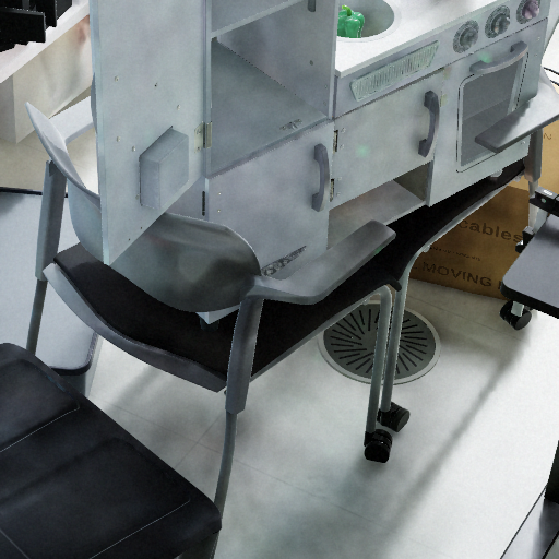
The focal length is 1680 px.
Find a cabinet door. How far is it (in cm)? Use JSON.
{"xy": [375, 132], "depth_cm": 274.5}
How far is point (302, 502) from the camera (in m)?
3.092
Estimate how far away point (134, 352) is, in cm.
273.3
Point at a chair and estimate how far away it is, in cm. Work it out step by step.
Position in the image: (147, 296)
Endpoints: (32, 307), (391, 306)
Apparent span = √((391 - 32)² + (307 - 306)²) = 359 px
Actual span ≈ 63.5 cm
Depth = focal length · actual span / apparent span = 1680 · 63.5 / 359 = 297.2 cm
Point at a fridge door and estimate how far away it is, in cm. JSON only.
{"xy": [134, 162], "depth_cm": 232.4}
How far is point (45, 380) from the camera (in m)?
2.893
